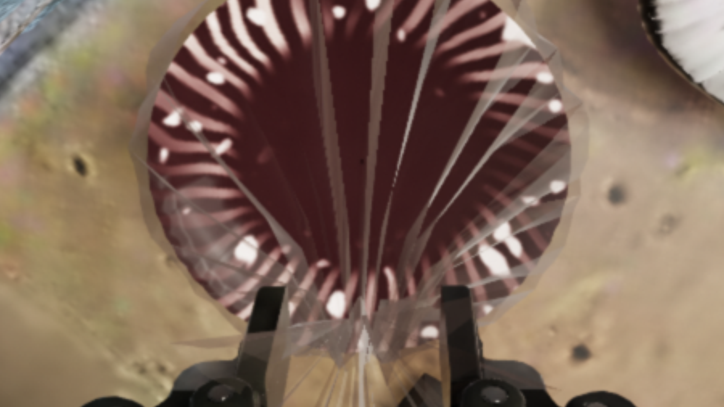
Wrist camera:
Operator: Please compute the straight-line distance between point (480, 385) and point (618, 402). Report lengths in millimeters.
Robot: 25
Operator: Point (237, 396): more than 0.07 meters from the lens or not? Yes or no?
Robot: Yes.
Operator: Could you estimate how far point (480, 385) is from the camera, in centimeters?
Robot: 13
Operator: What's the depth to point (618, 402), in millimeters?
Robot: 126
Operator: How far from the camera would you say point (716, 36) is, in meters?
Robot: 0.32
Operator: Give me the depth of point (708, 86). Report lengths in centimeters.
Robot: 34
